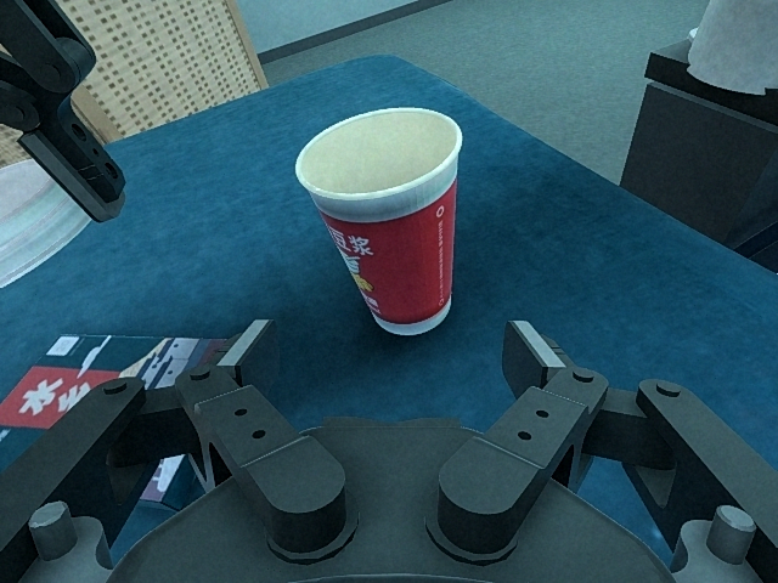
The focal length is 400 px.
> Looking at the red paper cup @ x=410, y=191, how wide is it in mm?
66
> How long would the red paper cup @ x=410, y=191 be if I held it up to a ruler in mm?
108
